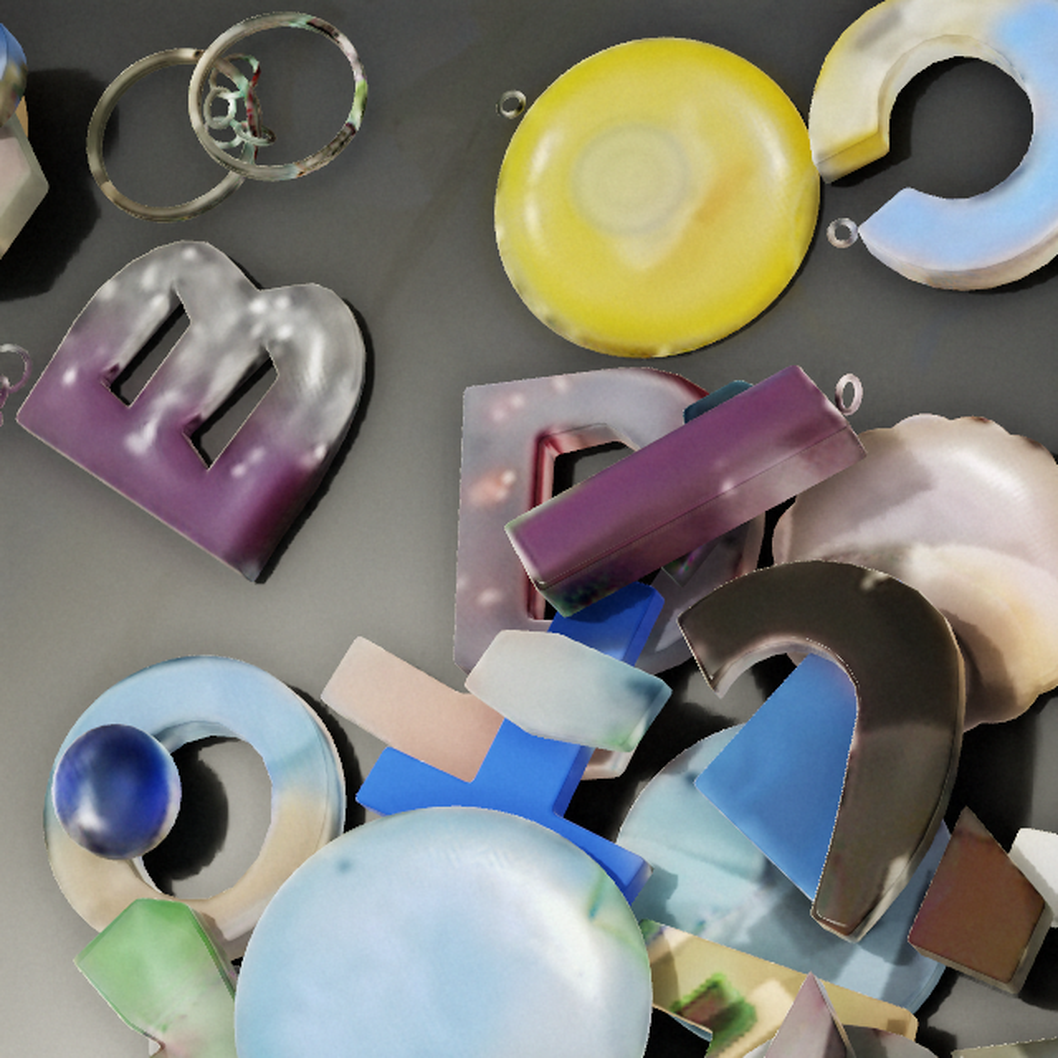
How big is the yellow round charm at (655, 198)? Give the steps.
Physical size ~ 4.9 cm
Endpoints: (537, 317), (773, 81)
Size in pixels = sqrt((773 - 537)**2 + (317 - 81)**2) = 334 px
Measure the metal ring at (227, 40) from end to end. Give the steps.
Physical size ~ 2.7 cm
Endpoints: (188, 95), (366, 95)
Size in pixels = 366 - 188 = 178 px
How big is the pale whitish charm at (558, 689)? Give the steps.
Physical size ~ 2.5 cm
Endpoints: (482, 656), (647, 729)
Size in pixels = sqrt((647 - 482)**2 + (729 - 656)**2) = 180 px
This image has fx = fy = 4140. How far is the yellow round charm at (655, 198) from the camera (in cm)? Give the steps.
Distance from the camera = focal length * physical size / size in pixels = 4140 * 4.9 / 334 = 60.7 cm
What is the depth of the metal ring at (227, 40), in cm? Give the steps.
Distance from the camera = focal length * physical size / size in pixels = 4140 * 2.7 / 178 = 62.8 cm
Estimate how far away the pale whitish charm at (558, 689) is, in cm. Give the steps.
Distance from the camera = focal length * physical size / size in pixels = 4140 * 2.5 / 180 = 57.5 cm
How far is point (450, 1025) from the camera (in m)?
0.555
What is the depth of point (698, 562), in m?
0.578
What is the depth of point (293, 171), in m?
0.621
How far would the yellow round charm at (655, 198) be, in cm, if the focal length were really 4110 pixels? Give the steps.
Distance from the camera = focal length * physical size / size in pixels = 4110 * 4.9 / 334 = 60.3 cm
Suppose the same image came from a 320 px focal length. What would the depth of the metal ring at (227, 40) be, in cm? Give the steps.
Distance from the camera = focal length * physical size / size in pixels = 320 * 2.7 / 178 = 4.9 cm
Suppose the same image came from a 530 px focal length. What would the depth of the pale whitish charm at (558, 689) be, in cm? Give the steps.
Distance from the camera = focal length * physical size / size in pixels = 530 * 2.5 / 180 = 7.4 cm
